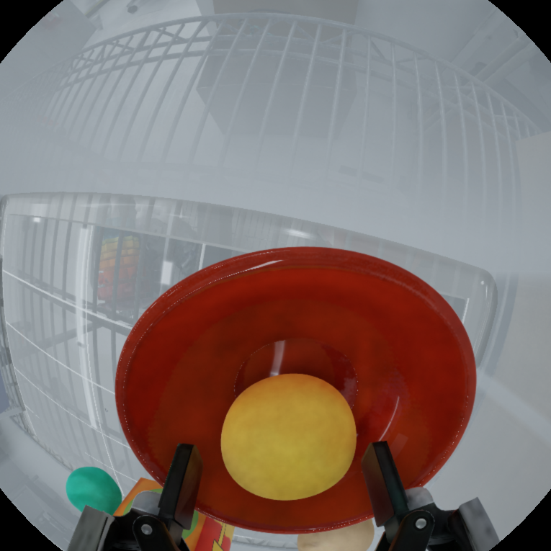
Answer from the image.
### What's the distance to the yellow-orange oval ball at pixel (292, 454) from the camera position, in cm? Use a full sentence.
The yellow-orange oval ball at pixel (292, 454) has a depth from the camera of 6.7 centimeters.

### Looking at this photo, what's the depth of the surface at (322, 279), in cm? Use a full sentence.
In camera coordinates, the surface at (322, 279) has a depth of 8.3 centimeters.

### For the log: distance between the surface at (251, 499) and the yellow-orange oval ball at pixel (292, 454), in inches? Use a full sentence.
As the crow flies, the surface at (251, 499) to the yellow-orange oval ball at pixel (292, 454) is 3.2 inches.

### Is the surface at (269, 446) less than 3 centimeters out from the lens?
No.

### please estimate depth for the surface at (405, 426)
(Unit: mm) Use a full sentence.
From the viewpoint of this photo, the surface at (405, 426) is 101 millimeters away.

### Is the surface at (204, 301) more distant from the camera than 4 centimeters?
Yes.

